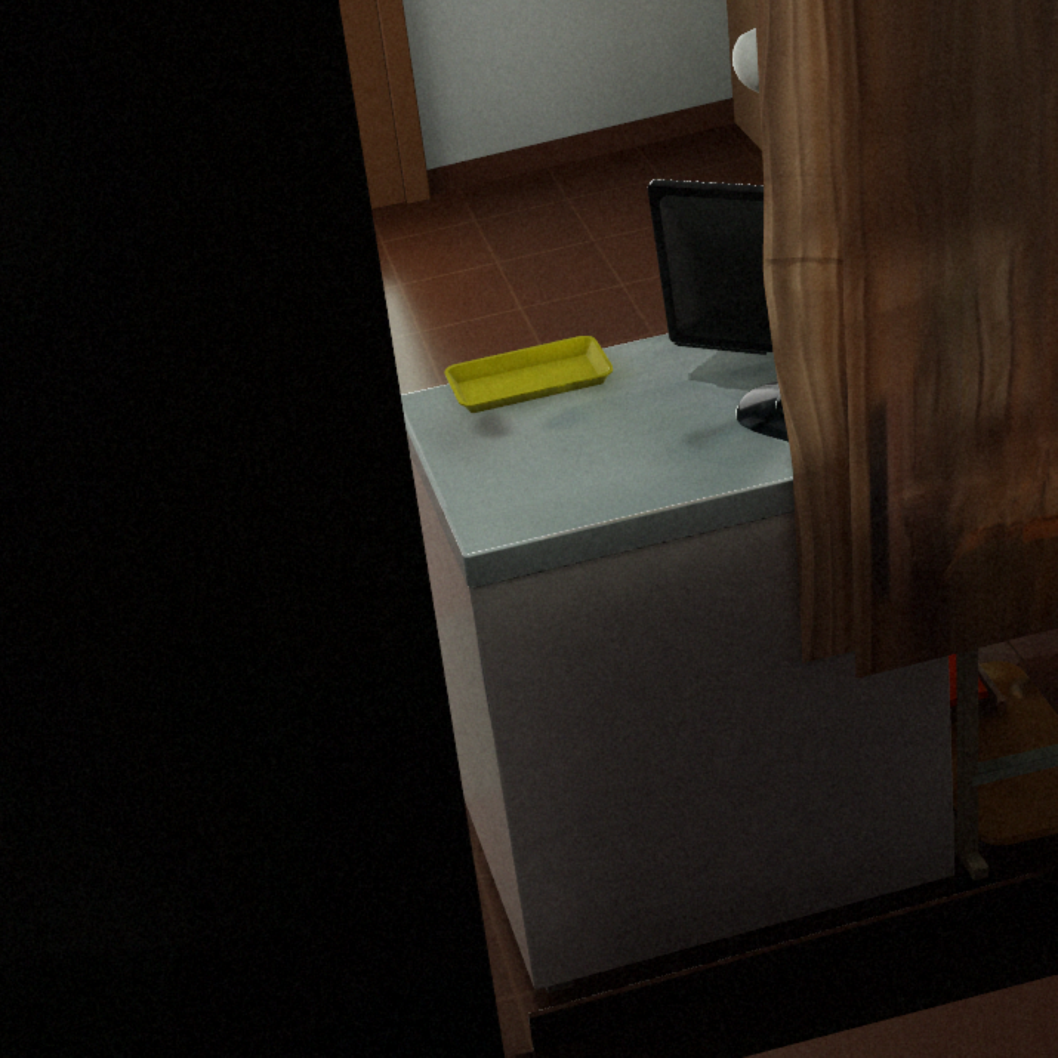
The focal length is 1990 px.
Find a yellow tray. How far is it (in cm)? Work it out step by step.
Pixel: (490, 376)
Opposite edges: (452, 391), (606, 356)
Span in pixels = sqrt((606 - 452)^2 + (391 - 356)^2) = 158 px
Physical span ≈ 24.9 cm
Distance from the camera = focal length * physical span / span in pixels = 1990 * 24.9 / 158 = 313.6 cm
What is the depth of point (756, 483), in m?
2.805
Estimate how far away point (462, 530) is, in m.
2.819
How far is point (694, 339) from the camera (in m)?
3.008
